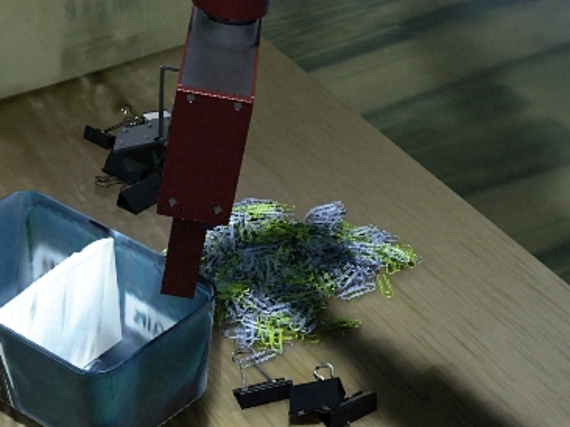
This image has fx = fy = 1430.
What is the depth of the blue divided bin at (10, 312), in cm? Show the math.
True size ≈ 15.1 cm
Edges: (7, 403), (113, 229)
Size in the image = √((113 − 7)² + (403 − 229)²) = 204 px
Depth = focal length × true size / size in the image = 1430 × 15.1 / 204 = 105.8 cm
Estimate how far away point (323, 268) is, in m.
1.158
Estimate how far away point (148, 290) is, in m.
1.065
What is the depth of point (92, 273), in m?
1.062
